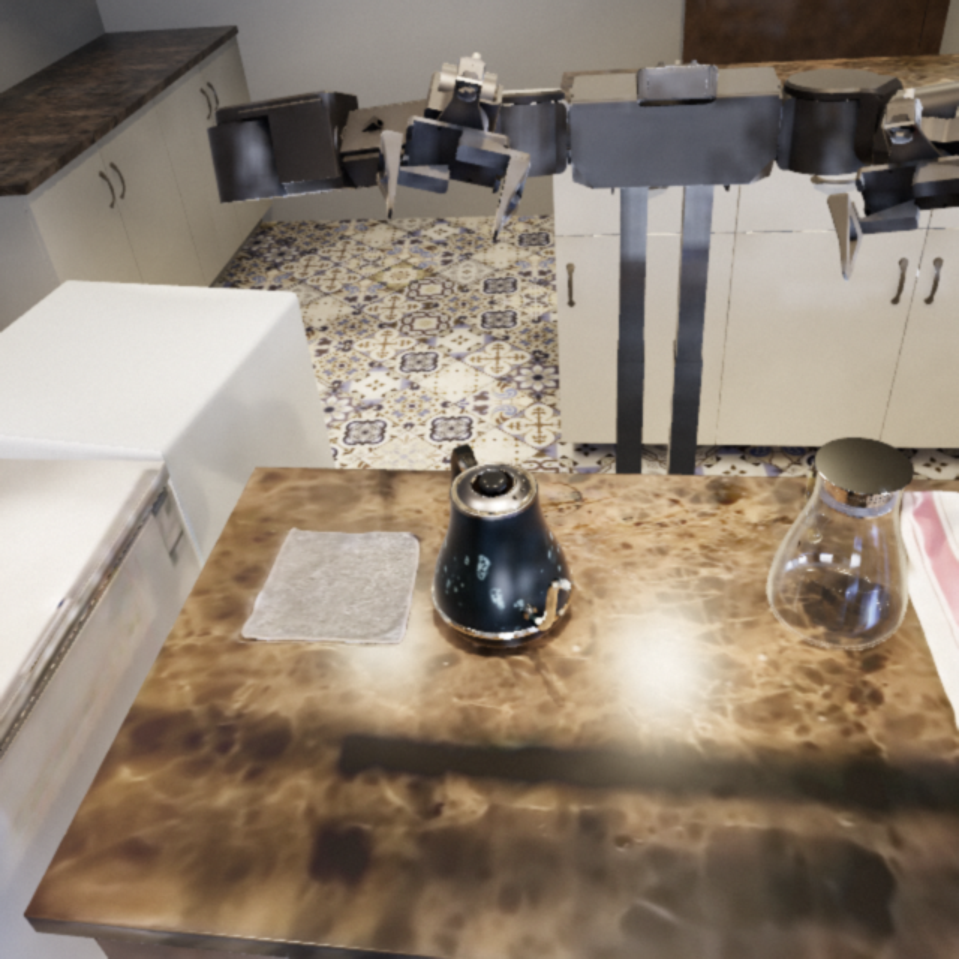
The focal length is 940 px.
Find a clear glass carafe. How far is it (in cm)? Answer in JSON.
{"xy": [826, 576], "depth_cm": 93.0}
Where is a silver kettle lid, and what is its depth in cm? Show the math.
Position in the image: (498, 492)
Opposite edges: (455, 489), (531, 489)
Size in the image = 531 − 455 = 76 px
Real size ≈ 7.9 cm
Distance from the camera = focal length × real size / size in the image = 940 × 7.9 / 76 = 97.7 cm
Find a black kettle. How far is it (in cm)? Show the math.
Position in the image: (513, 564)
Opposite edges: (443, 540), (567, 558)
Size in the image = √((567 − 443)² + (558 − 540)²) = 125 px
Real size ≈ 13.8 cm
Distance from the camera = focal length × real size / size in the image = 940 × 13.8 / 125 = 103.8 cm
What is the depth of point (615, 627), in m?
1.030
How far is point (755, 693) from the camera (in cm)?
94.6
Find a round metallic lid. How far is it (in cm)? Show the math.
Position in the image: (850, 460)
Opposite edges: (815, 454), (910, 482)
Size in the image = √((910 − 815)² + (482 − 454)²) = 99 px
Real size ≈ 9.0 cm
Distance from the camera = focal length × real size / size in the image = 940 × 9.0 / 99 = 85.5 cm
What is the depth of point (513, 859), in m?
0.826
